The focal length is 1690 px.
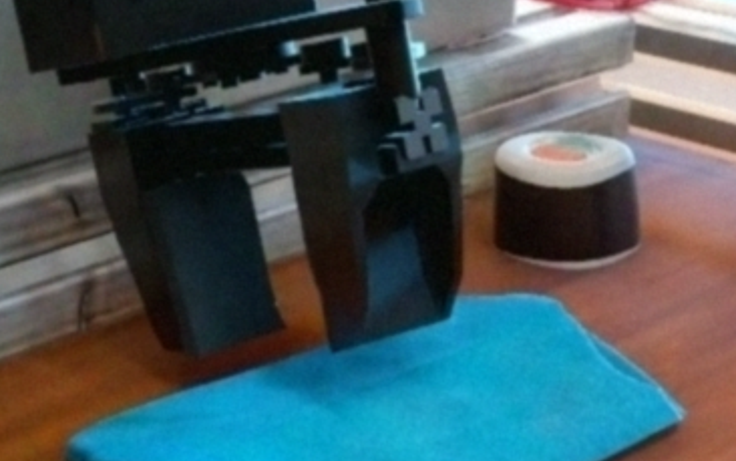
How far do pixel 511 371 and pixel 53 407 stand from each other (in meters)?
0.10

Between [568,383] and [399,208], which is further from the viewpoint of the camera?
[568,383]

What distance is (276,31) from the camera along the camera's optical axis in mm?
301

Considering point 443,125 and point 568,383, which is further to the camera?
point 568,383

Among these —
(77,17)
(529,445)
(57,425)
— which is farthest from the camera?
(57,425)

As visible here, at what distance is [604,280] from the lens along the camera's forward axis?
417mm

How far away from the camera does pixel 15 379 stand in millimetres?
370

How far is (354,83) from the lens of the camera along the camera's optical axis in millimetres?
301

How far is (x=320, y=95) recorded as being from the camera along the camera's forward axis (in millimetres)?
299

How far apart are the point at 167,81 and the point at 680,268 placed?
5.97 inches

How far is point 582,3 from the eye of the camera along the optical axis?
50.8cm

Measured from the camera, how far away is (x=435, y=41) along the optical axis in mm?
458

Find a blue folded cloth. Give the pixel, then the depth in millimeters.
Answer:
(427, 427), 324 millimeters

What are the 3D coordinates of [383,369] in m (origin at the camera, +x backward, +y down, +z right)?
(-0.344, 0.028, 0.003)

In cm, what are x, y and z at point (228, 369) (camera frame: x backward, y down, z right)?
(-37.4, 3.1, -3.1)

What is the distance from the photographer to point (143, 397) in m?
0.36

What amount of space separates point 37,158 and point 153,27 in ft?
0.28

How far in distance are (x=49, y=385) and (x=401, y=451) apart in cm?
9.1
